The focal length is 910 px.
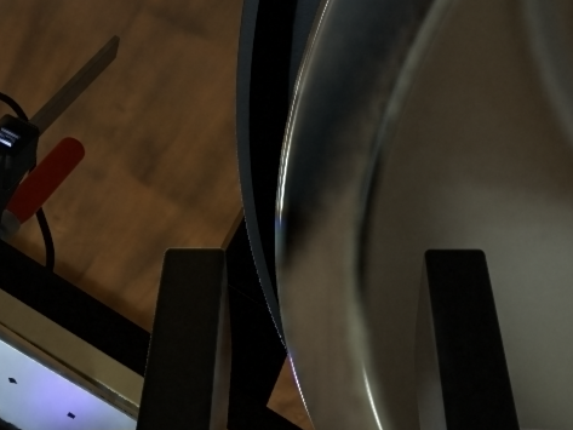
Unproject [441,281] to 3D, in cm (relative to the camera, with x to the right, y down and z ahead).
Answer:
(1.8, 0.8, 10.7)

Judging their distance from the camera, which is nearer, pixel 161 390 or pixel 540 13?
pixel 161 390

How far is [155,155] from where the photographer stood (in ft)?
5.016

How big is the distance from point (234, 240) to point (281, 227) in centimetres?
59.8

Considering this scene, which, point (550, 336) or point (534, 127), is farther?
point (534, 127)

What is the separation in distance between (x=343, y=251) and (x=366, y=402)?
3.0 cm

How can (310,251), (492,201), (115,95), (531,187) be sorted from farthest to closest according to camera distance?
1. (115,95)
2. (531,187)
3. (492,201)
4. (310,251)

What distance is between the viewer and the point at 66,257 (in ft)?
5.831

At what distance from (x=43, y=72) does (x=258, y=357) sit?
96.9 centimetres

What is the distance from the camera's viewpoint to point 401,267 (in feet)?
0.463

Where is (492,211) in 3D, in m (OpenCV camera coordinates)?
(0.046, -0.001, 0.200)

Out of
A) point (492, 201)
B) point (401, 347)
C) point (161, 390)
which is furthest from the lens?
point (492, 201)

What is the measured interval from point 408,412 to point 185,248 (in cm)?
5.4

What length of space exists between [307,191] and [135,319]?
177.0cm

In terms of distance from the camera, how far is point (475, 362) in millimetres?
97

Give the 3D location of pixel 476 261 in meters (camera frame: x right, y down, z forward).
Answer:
(0.023, 0.006, 0.109)

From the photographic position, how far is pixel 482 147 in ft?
0.653

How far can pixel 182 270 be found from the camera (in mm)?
108

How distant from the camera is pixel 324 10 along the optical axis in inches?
3.63

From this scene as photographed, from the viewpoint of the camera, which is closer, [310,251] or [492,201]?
[310,251]

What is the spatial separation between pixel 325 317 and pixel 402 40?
0.145 ft

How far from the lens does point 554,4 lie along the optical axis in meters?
0.241

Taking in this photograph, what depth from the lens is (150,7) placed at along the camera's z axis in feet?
4.402
